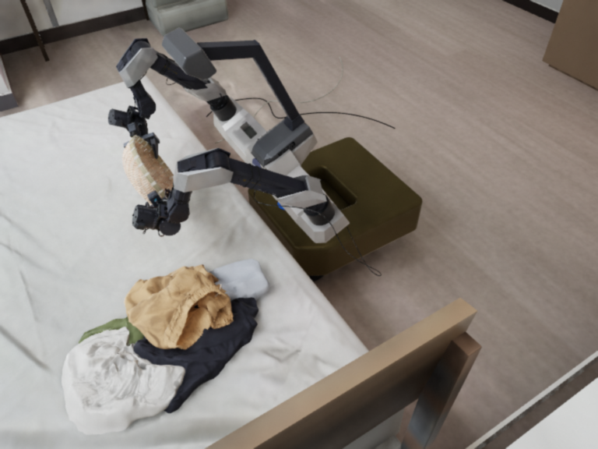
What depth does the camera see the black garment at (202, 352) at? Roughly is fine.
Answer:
4 feet
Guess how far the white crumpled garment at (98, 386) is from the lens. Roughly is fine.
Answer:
4 feet
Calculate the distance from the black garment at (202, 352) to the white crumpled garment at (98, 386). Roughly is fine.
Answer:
1 foot
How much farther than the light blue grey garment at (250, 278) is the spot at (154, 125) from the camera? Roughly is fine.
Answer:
2 feet
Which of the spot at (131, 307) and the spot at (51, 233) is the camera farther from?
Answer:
The spot at (51, 233)
